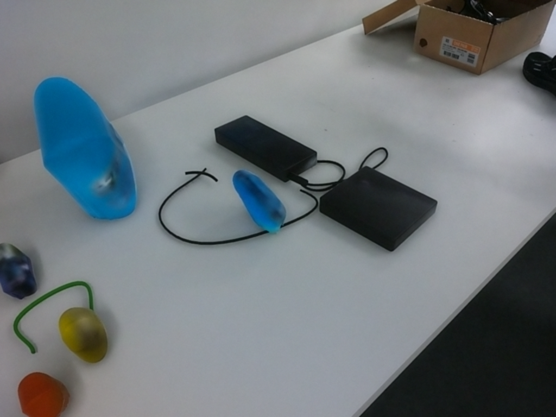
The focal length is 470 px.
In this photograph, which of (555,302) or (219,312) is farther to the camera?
(555,302)

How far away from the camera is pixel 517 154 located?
35.52 inches

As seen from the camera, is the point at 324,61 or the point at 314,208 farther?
the point at 324,61

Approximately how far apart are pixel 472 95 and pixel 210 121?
608 millimetres

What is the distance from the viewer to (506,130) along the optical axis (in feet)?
3.177

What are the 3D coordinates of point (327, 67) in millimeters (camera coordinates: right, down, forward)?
(128, -367, 1213)

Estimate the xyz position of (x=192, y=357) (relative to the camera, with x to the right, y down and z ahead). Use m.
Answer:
(-0.107, 0.185, 0.581)

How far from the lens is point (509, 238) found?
2.392ft

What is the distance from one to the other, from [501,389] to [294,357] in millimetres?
1027

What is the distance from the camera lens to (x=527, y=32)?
1.211m

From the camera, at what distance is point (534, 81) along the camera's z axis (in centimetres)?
111.2

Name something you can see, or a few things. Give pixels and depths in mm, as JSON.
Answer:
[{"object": "laptop charger", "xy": [244, 138], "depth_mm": 900}, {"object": "dark blue packet", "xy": [17, 280], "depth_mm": 624}, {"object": "blue bag", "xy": [73, 128], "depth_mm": 644}]

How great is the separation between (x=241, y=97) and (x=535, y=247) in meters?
1.301

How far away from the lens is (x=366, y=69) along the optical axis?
1202 millimetres

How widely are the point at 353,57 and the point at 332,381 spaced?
3.111ft

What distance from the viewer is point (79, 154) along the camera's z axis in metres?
0.636

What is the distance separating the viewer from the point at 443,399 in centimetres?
130.7

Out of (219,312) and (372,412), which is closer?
(219,312)
